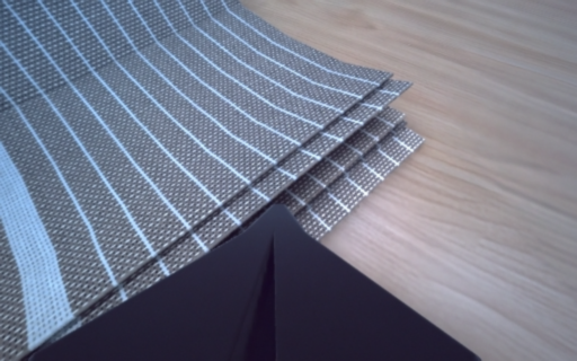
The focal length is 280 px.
> Of the spot at pixel 83,88 and the spot at pixel 453,308, which sits deeper in the scene? Reply in plain English.
Between the spot at pixel 83,88 and the spot at pixel 453,308, the more distant from the lens is the spot at pixel 83,88.
> Estimate the distance from the camera to the spot at pixel 2,264. Report lengths in meters. Reply in plain English.
The spot at pixel 2,264 appears at a camera distance of 0.095 metres.
> How far does the camera sit from the spot at pixel 12,252, in meters? Reply in plain English.
Seen from the camera, the spot at pixel 12,252 lies at a depth of 0.097 metres.
